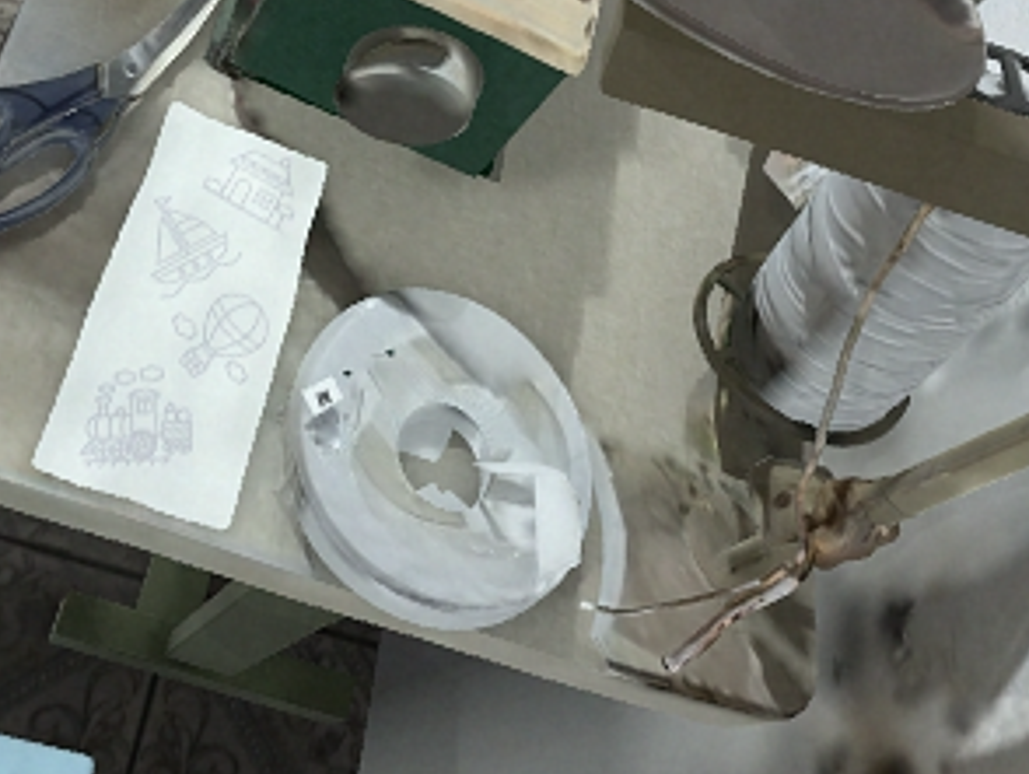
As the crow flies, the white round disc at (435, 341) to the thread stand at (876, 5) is 335mm.
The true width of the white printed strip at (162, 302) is 93mm.
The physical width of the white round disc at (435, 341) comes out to 162mm.
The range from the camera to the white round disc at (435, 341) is 557mm.
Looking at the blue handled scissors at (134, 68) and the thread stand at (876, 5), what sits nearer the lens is the thread stand.
